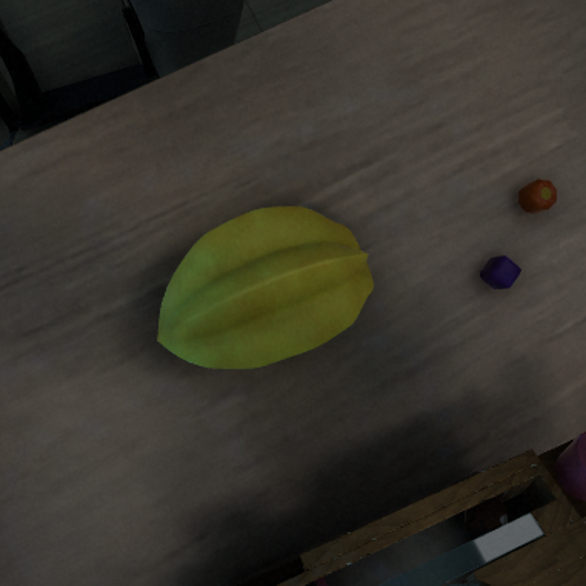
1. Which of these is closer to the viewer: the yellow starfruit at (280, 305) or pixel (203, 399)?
the yellow starfruit at (280, 305)
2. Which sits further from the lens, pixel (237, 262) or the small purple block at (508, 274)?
the small purple block at (508, 274)
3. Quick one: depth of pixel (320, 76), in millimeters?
roughly 270 mm
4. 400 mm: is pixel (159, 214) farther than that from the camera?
no
